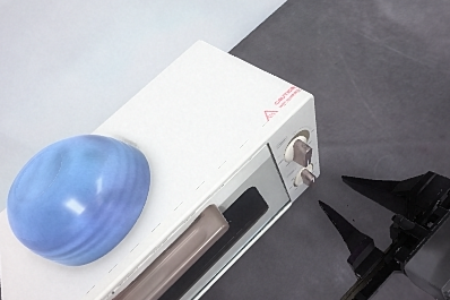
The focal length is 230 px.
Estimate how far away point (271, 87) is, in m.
0.236
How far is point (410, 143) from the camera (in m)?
0.367
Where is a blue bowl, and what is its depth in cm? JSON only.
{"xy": [84, 208], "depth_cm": 18.5}
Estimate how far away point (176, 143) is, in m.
0.245
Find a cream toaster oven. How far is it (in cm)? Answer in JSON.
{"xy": [214, 133], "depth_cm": 23.4}
